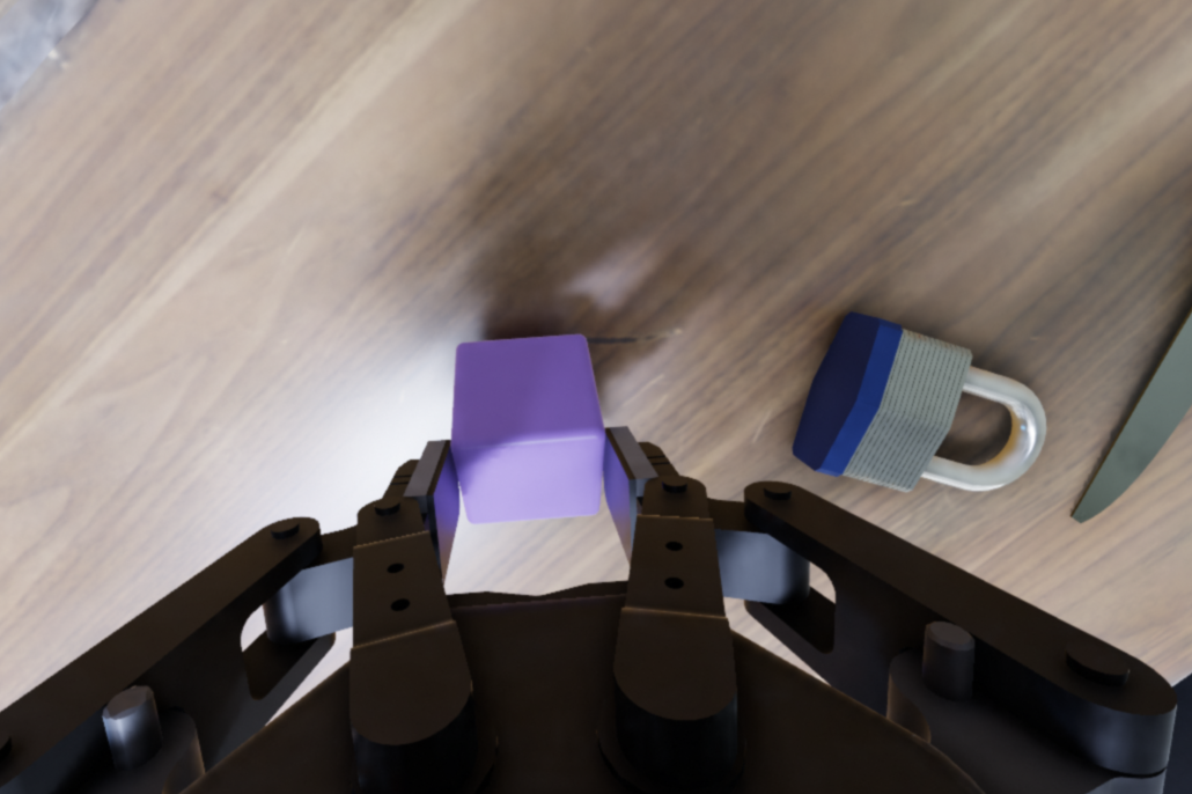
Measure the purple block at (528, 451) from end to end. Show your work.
Physical span ≈ 5.5 cm
Edge pixels: (520, 338), (533, 519)
Span in pixels = √((533 - 520)² + (519 - 338)²) = 181 px
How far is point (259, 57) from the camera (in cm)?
17.7
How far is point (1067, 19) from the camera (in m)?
0.185
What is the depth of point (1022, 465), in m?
0.199
